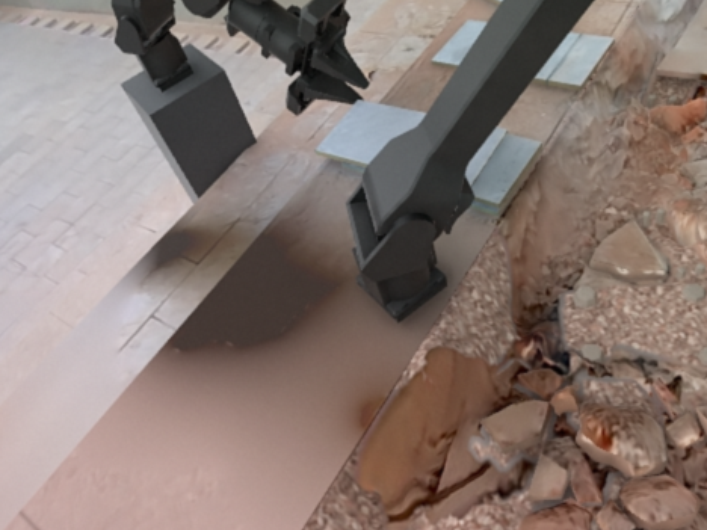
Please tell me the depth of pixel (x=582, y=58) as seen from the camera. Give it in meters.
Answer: 0.737 m
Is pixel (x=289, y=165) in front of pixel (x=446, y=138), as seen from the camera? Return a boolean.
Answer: False
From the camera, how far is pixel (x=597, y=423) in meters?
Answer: 0.505 m
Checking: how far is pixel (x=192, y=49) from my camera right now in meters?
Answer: 1.020 m
